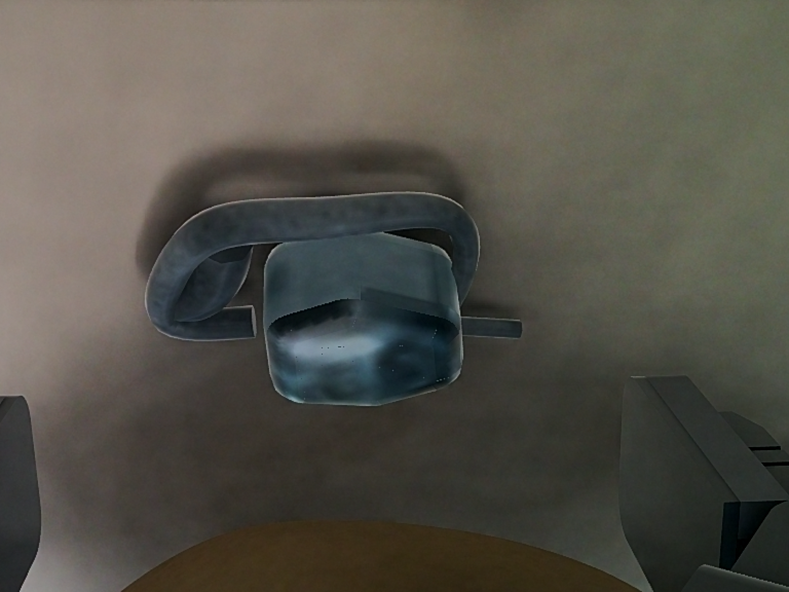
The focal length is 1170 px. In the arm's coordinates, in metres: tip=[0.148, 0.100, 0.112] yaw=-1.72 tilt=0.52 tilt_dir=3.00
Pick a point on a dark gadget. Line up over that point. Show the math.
Dark gadget: pixel (379, 295)
Spot straight below the gripper: (317, 157)
Error right in the picture ≈ 0.009 m
Error up in the picture ≈ -0.014 m
Picture right, in the arm's axes = (cos(yaw), sin(yaw)) = (cos(-1.72), sin(-1.72)) = (-0.149, -0.989)
Picture up, in the arm's axes = (-sin(yaw), cos(yaw)) = (0.989, -0.149)
Move = error right * picture right + error up * picture up = 0.009 * (-0.149, -0.989) + (-0.014) * (0.989, -0.149) = (-0.015, -0.007) m
Target = tip + move = (0.148, 0.100) + (-0.015, -0.007) = (0.133, 0.093) m
Distance to move = sqrt((-0.015)^2 + (-0.007)^2) = 0.017 m
Lined up before moving (within 0.02 m)? 0.017 < 0.02, so yes
